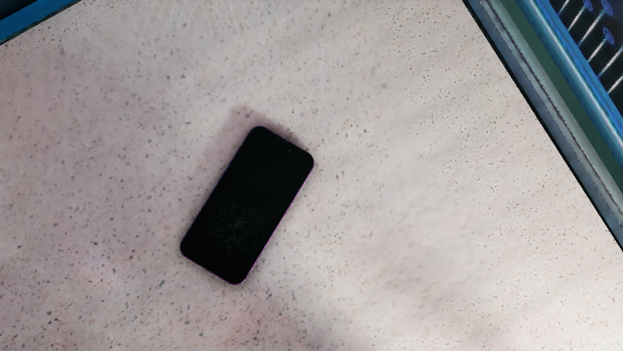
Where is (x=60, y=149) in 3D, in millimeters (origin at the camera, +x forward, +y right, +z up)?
(1481, -241, 25)

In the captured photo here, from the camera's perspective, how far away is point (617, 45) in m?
1.418

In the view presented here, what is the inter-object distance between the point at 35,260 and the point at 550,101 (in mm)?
537

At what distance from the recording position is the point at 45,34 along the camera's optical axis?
1502mm

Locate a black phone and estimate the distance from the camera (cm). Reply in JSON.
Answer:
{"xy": [234, 218], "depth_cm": 146.4}

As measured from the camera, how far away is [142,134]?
58.50 inches

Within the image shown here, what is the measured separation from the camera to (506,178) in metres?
1.488

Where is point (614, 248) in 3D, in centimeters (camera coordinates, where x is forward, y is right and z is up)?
(147.8, 29.0, -7.0)

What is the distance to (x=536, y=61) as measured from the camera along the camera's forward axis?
156.3 centimetres

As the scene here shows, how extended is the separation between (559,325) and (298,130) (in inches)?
12.21

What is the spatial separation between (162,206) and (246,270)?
0.102 metres

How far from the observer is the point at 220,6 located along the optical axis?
1.512 m

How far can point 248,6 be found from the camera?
1513mm

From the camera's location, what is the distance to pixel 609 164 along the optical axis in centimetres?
227.2

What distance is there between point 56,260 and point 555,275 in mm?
475
